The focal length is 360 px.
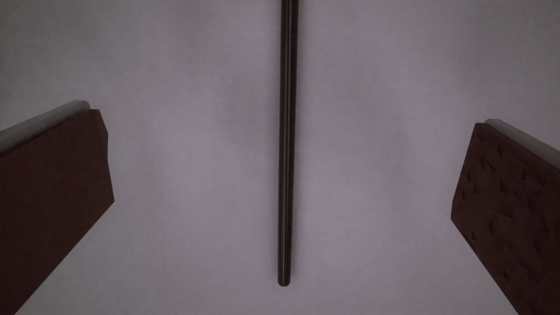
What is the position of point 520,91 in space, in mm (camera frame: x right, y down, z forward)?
(84, -23, 126)

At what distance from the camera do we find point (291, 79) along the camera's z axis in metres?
0.122

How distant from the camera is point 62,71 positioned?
0.129 metres

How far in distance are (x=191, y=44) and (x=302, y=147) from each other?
53mm

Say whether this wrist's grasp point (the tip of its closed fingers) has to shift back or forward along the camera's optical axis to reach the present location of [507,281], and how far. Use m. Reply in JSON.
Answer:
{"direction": "back", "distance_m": 0.021}

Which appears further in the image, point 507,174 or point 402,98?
point 402,98

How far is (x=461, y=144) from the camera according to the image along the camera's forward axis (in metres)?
0.132

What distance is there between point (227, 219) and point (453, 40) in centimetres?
10.4

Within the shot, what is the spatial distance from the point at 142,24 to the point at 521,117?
13.7cm

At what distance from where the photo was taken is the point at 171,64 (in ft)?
0.417

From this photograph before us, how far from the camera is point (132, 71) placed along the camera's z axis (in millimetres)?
128

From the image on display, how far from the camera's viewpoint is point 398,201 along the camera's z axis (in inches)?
5.49

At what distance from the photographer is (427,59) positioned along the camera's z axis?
0.124 m

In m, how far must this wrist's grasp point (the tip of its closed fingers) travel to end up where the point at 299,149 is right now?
0.048

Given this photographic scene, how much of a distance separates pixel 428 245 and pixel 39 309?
0.552 feet

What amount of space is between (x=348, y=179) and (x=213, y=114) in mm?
56

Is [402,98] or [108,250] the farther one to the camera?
[108,250]

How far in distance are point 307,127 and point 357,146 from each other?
0.020 metres

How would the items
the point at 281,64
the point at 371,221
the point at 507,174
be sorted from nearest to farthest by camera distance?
the point at 507,174
the point at 281,64
the point at 371,221

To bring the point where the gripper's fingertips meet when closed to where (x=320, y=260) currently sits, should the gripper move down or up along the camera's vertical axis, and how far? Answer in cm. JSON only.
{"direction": "down", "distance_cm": 4.1}

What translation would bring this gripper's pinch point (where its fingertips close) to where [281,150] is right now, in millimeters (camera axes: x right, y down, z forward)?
(0, -4, 42)

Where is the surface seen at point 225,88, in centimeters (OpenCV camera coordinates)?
(-1.9, -2.5, 12.9)

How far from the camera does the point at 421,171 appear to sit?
0.136 metres

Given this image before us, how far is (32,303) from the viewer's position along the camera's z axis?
158 mm

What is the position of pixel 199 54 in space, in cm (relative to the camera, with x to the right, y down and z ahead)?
(-2.8, -3.6, 12.6)

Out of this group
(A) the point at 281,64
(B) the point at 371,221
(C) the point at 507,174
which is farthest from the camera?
(B) the point at 371,221
